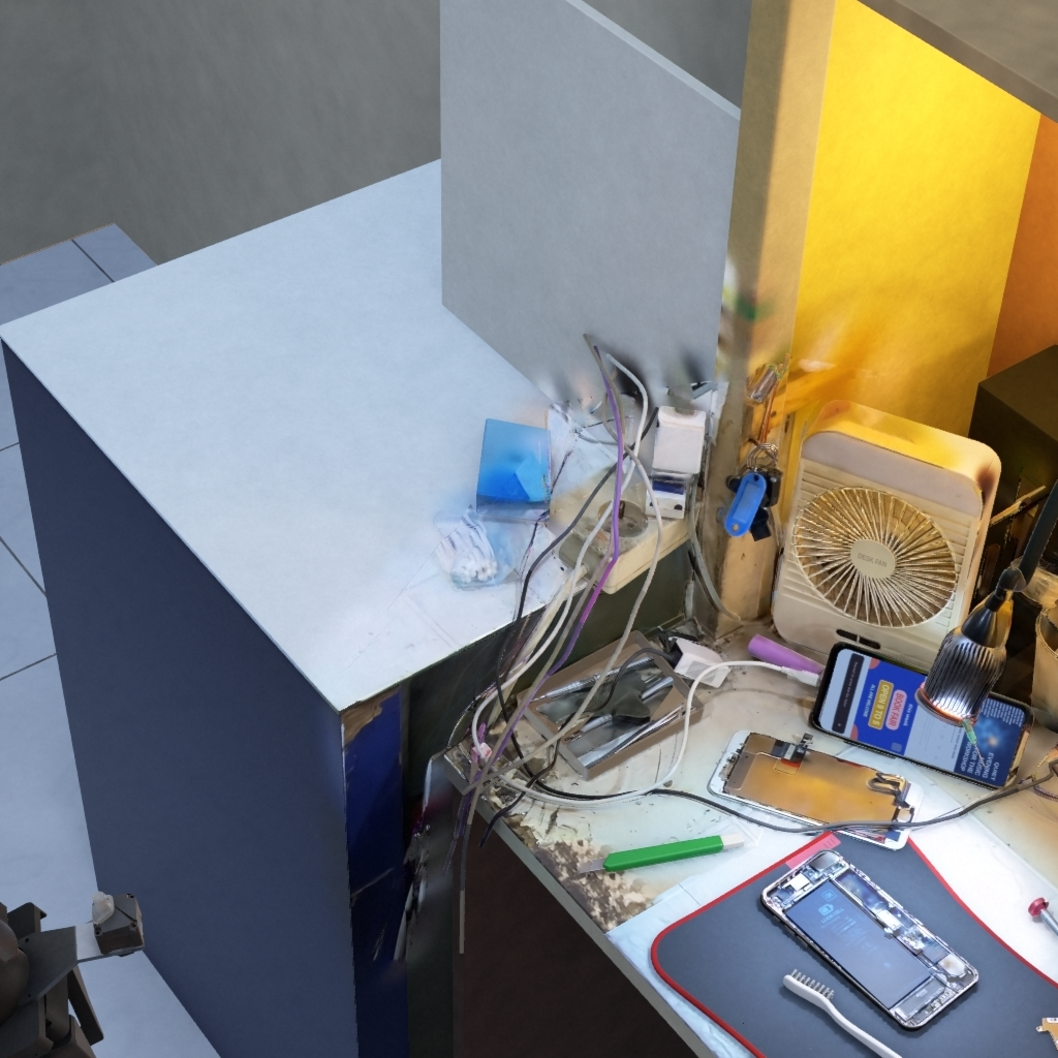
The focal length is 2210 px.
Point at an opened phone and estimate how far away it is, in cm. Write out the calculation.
Position in the image: (896, 954)
Edge pixels: (790, 871), (948, 1007)
Size in pixels = sqrt((948 - 790)^2 + (1007 - 871)^2) = 208 px
Real size: about 15.6 cm
Depth = focal length * real size / size in pixels = 2210 * 15.6 / 208 = 165.8 cm
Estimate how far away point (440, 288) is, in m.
2.047
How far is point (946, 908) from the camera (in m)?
1.639
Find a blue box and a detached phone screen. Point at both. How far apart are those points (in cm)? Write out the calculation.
Blue box: at (515, 452), depth: about 184.4 cm
Detached phone screen: at (749, 765), depth: about 173.7 cm
Gap in the image plane: about 31.0 cm
Depth gap = 184.4 - 173.7 = 10.7 cm
Straight-line distance = sqrt(gap in the image plane^2 + depth gap^2) = sqrt(31.0^2 + 10.7^2) = 32.8 cm
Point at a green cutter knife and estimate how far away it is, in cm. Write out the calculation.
Position in the image: (660, 856)
Edge pixels: (580, 867), (744, 840)
Size in pixels = sqrt((744 - 580)^2 + (867 - 840)^2) = 166 px
Real size: about 12.7 cm
Depth = focal length * real size / size in pixels = 2210 * 12.7 / 166 = 169.1 cm
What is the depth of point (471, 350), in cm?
198.0
